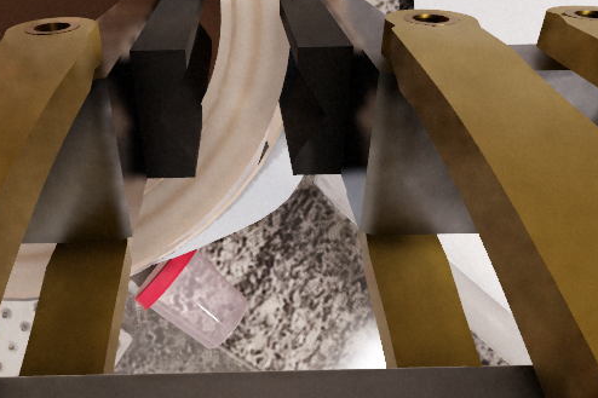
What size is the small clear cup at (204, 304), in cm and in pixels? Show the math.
Real span ~ 4.9 cm
Edges: (175, 280), (234, 329)
Span in pixels = sqrt((234 - 175)**2 + (329 - 280)**2) = 77 px
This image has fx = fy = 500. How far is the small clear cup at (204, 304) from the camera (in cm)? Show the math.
Depth = focal length * real span / span in pixels = 500 * 4.9 / 77 = 31.8 cm
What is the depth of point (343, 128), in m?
0.07
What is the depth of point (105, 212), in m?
0.06
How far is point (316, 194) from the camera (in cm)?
35.5
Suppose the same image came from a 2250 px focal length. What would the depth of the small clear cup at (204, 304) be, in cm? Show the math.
Depth = focal length * real span / span in pixels = 2250 * 4.9 / 77 = 143.2 cm
